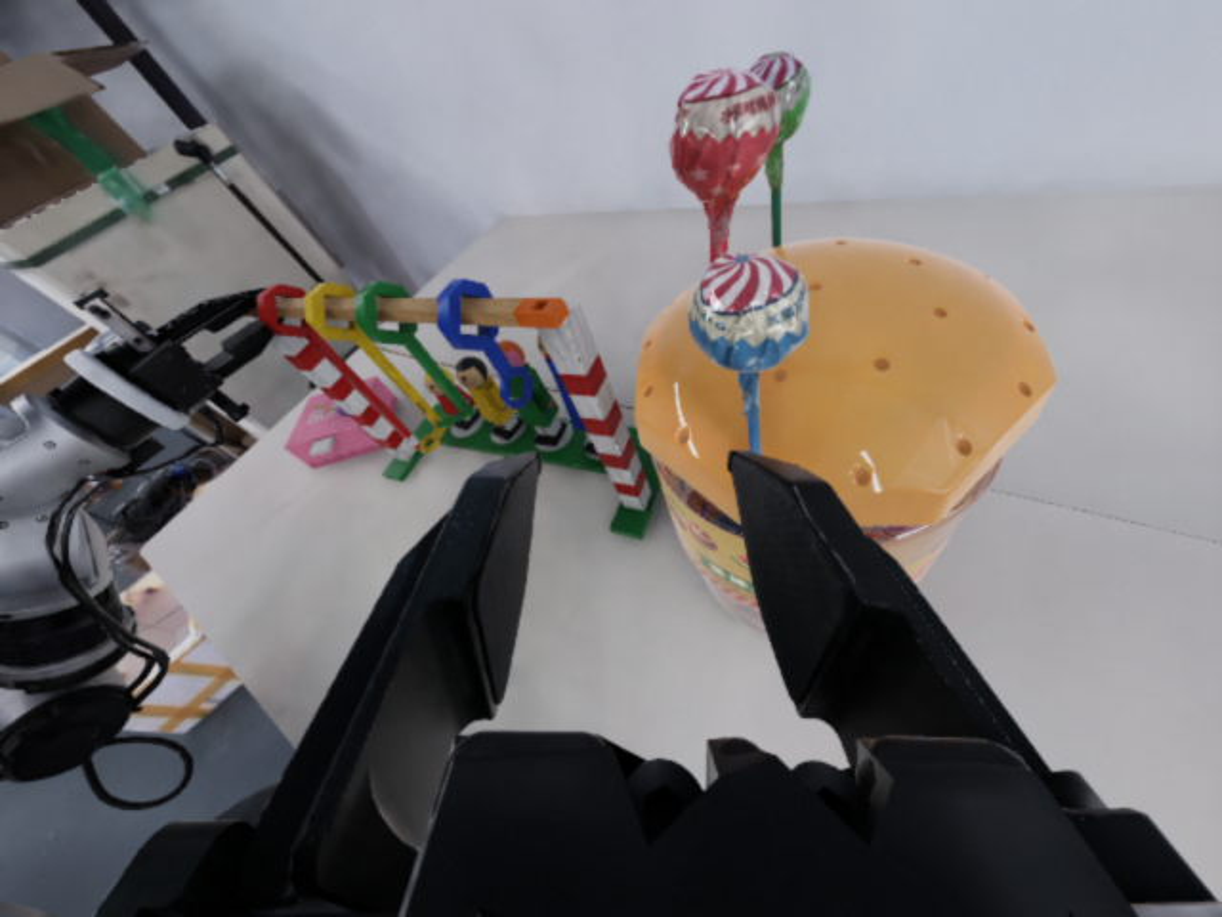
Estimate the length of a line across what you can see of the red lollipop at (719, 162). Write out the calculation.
Real span ≈ 2.3 cm
Edges: (670, 140), (753, 177)
Span in pixels = sqrt((753 - 670)^2 + (177 - 140)^2) = 91 px
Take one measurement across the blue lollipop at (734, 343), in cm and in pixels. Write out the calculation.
Real span ≈ 2.2 cm
Edges: (689, 326), (780, 361)
Span in pixels = sqrt((780 - 689)^2 + (361 - 326)^2) = 97 px
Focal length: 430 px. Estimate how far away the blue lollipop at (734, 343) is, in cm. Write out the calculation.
Distance from the camera = focal length * real span / span in pixels = 430 * 2.2 / 97 = 9.8 cm
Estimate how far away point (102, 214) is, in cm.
73.4
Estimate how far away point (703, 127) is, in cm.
10.0
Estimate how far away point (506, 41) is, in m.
0.64
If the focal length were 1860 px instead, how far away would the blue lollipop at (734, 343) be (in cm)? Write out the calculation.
Distance from the camera = focal length * real span / span in pixels = 1860 * 2.2 / 97 = 42.2 cm
